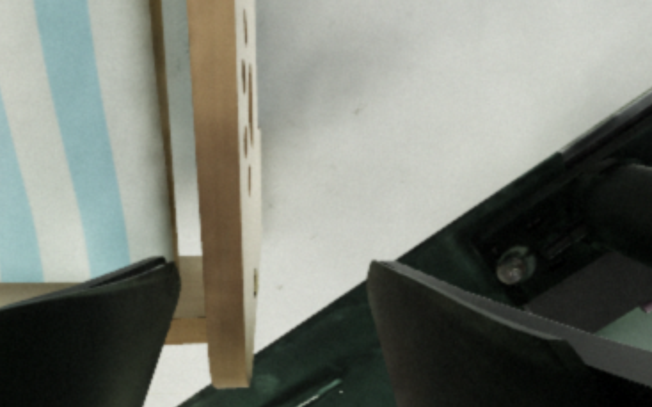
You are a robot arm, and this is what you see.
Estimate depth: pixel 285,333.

29 cm

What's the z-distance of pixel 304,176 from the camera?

25 cm

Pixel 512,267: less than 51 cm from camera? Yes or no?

Yes

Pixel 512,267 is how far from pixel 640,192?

9 cm

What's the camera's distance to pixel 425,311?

8 cm

